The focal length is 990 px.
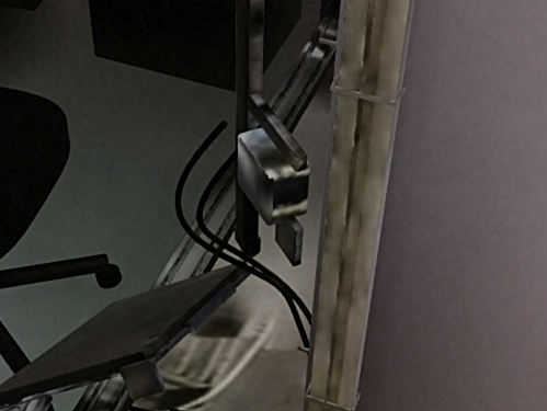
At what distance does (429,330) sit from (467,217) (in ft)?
0.32

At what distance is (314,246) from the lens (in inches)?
53.33

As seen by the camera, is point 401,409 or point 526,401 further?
point 401,409

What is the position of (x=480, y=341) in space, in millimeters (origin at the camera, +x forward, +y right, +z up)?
(590, 123, -81)

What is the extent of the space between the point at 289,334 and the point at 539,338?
0.69 m

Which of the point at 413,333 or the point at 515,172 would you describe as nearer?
the point at 515,172

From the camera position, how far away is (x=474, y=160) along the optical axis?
50.4 centimetres

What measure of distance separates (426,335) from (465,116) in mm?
170

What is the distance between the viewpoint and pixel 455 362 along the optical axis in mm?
611

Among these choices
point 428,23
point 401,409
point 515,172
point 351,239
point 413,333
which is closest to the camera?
point 428,23

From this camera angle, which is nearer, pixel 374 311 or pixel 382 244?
pixel 382 244

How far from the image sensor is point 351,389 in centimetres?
64.4

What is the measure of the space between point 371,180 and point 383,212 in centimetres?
3.0

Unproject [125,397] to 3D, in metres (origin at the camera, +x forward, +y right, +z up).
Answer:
(1.186, -0.176, -0.228)

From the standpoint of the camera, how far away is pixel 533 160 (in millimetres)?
490

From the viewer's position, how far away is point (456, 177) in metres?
0.52

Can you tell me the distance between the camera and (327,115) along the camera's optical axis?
1560 mm

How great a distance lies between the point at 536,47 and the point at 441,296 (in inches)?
7.12

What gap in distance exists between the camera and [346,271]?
58.5 centimetres

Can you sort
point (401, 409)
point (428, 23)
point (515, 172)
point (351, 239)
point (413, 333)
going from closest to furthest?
1. point (428, 23)
2. point (515, 172)
3. point (351, 239)
4. point (413, 333)
5. point (401, 409)

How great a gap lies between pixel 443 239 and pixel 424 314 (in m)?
0.07

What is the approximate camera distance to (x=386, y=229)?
1.833 feet

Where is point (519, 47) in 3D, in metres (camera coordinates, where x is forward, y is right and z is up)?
(0.452, 0.113, 0.072)
